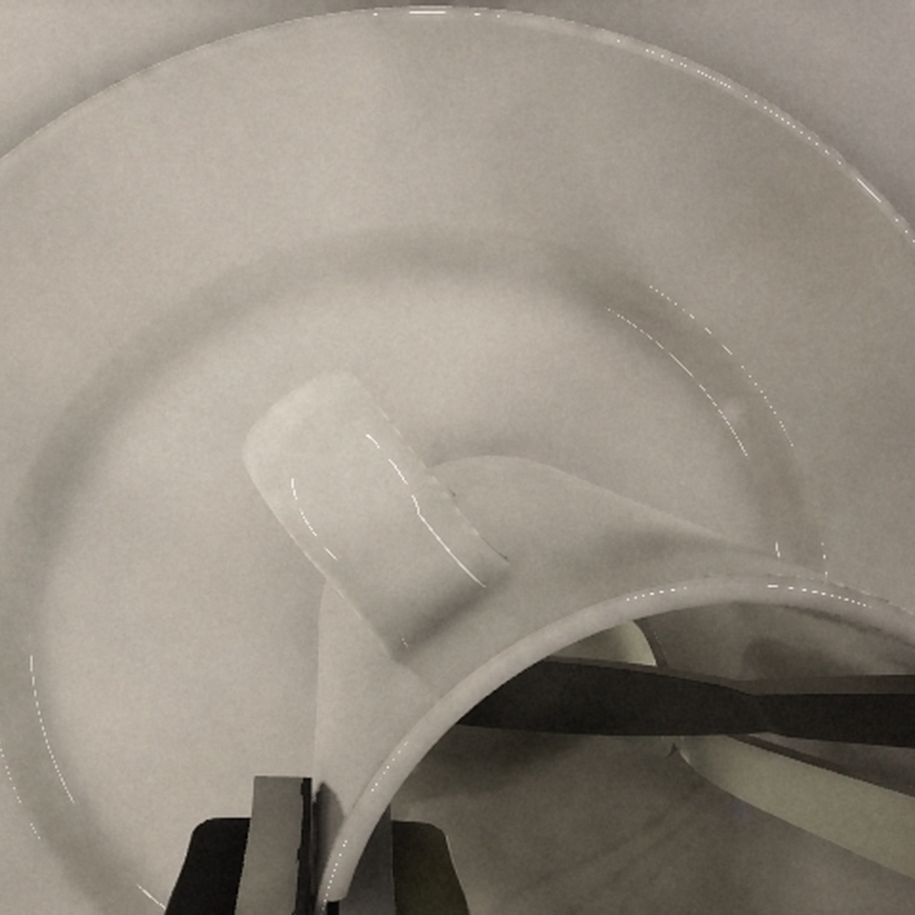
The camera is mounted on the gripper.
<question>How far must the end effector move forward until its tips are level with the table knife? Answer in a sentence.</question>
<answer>Measured along the approach axis, the fingertips are short of the table knife by 1.3 inches.</answer>
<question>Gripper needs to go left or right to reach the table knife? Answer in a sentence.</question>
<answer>Aligning the TCP with the table knife requires a shift to the right.</answer>
